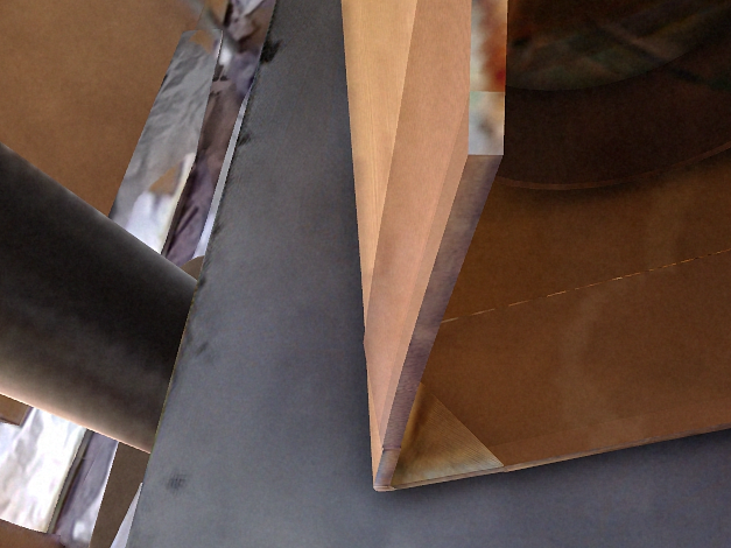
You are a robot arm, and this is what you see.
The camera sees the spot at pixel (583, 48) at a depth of 10.6 inches.
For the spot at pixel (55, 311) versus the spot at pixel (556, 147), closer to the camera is the spot at pixel (556, 147).
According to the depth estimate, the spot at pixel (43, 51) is 62.8 inches from the camera.
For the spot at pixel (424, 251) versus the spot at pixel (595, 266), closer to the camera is the spot at pixel (424, 251).
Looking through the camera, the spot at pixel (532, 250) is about 11.0 inches away.
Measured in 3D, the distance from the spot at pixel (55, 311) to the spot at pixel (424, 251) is 14.5 inches.
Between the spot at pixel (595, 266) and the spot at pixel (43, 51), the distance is 61.0 inches.
